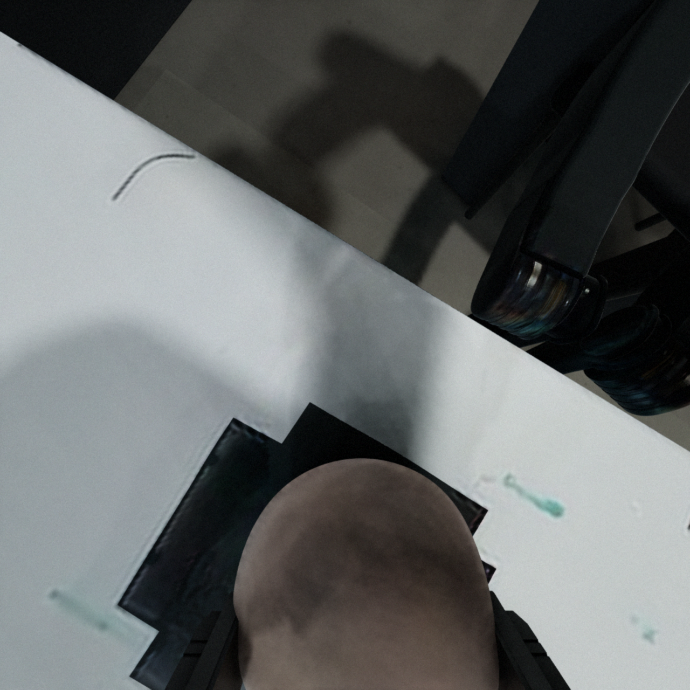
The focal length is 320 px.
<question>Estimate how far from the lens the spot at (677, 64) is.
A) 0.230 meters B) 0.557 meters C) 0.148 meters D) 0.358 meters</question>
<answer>D</answer>
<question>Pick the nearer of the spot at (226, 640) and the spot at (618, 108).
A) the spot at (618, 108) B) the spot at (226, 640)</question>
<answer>B</answer>
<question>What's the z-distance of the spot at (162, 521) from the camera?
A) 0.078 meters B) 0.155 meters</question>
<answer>B</answer>
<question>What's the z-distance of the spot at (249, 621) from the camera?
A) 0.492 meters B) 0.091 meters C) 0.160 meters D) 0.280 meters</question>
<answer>B</answer>
